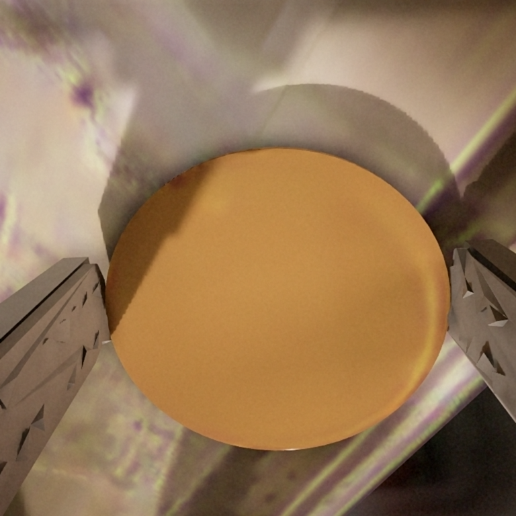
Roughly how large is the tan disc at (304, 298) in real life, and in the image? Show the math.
True size ≈ 5.6 cm
Edge pixels: (105, 298), (449, 298)
Size in the image = 449 − 105 = 344 px
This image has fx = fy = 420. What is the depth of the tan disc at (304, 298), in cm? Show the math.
Distance = focal length × true size / size in the image = 420 × 5.6 / 344 = 6.8 cm
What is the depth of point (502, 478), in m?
0.256
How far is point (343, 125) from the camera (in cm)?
6.9
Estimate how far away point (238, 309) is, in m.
0.069
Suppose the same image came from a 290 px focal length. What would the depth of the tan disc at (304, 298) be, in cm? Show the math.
Distance = focal length × true size / size in the image = 290 × 5.6 / 344 = 4.7 cm
